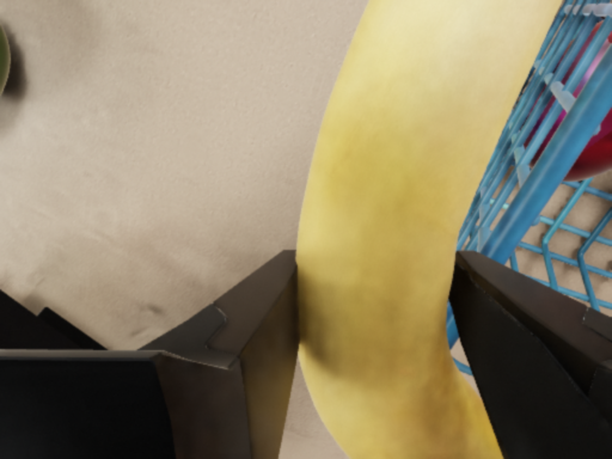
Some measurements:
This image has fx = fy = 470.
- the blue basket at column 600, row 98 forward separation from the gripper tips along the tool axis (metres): 0.030
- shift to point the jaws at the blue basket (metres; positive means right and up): (0.058, 0.036)
